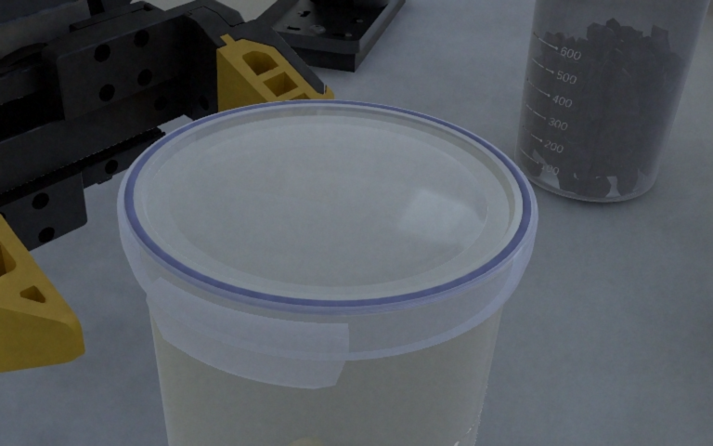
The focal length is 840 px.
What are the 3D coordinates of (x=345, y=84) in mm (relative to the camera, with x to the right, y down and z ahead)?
(-8, -101, 613)

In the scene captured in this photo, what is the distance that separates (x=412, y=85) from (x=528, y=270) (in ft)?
0.76

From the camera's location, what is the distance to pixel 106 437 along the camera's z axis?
12.56 inches

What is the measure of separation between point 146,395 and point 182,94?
0.12 meters

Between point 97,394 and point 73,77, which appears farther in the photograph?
point 97,394

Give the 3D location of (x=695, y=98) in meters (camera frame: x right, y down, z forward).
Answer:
(0.251, -0.092, 0.622)

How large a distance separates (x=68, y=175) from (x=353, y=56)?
0.36m

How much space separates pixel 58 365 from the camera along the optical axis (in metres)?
0.35

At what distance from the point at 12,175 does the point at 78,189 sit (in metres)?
0.03

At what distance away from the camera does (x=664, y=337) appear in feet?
1.26

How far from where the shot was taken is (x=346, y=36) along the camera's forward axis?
2.022 ft

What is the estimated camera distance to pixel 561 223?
46.4 cm

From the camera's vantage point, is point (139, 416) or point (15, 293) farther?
point (139, 416)

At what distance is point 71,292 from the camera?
15.45 inches

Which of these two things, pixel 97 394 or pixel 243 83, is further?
pixel 97 394

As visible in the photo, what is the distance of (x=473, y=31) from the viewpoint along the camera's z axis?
72.2 centimetres

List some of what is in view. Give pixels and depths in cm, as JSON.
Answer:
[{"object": "clear jar", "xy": [225, 358], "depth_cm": 16.8}]

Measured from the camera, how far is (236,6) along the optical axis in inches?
59.07
